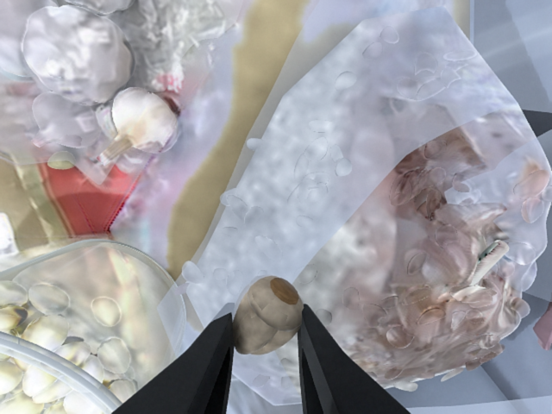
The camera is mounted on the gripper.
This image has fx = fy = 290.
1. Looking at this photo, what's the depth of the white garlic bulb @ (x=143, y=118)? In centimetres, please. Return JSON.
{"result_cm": 17.2}
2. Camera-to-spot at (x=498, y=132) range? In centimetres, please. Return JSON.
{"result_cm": 13.2}
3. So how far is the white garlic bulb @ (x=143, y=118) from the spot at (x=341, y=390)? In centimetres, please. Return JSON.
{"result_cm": 17.2}
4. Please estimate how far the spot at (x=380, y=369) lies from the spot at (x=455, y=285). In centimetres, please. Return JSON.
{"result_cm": 7.6}
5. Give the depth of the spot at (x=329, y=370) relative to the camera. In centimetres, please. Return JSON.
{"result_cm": 6.5}
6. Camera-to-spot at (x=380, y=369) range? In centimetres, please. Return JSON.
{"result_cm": 17.4}
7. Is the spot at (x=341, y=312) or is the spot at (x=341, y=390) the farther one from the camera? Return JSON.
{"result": "spot at (x=341, y=312)"}
